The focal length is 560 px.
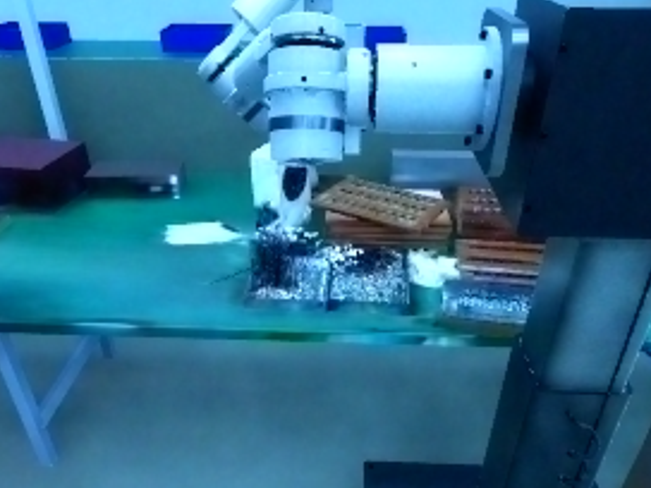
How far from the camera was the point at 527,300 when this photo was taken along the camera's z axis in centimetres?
112.2

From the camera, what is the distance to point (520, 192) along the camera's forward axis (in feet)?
2.063

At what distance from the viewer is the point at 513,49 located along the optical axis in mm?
555

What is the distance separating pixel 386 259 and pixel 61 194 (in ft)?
3.092

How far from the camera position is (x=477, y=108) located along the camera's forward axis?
614 mm

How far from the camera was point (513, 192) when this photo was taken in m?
0.656

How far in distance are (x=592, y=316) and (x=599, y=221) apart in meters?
0.158

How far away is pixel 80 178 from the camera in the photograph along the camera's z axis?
1663 mm

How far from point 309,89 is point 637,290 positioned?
0.470m

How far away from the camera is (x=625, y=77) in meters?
0.550

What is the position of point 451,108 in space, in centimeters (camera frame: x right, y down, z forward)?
(13.5, -14.1, 61.5)

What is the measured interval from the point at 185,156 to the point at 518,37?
1.441 meters

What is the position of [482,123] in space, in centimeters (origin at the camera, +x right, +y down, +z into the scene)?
(17.0, -12.7, 62.0)

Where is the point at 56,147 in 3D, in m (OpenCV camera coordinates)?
(-0.773, -0.268, 1.635)

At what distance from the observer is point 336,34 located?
24.66 inches

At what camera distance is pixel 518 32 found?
21.83 inches

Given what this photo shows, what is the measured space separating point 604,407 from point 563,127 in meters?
0.417

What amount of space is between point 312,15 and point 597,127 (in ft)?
1.029

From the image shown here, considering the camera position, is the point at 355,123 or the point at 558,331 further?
the point at 558,331
